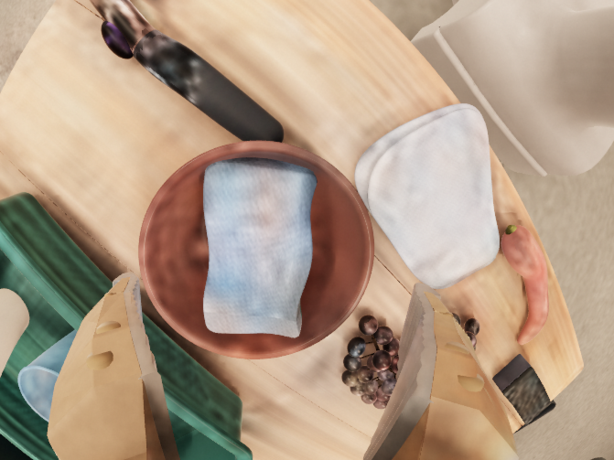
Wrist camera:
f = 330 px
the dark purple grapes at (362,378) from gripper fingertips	19.8 cm
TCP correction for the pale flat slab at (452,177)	14.4 cm to the right and 4.3 cm up
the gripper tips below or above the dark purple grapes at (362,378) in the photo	above
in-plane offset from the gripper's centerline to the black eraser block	31.3 cm to the right and 18.7 cm down
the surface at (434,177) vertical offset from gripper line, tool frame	4.1 cm up
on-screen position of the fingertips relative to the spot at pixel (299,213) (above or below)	below
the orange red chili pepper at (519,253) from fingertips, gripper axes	21.7 cm to the right, 1.3 cm down and 8.6 cm forward
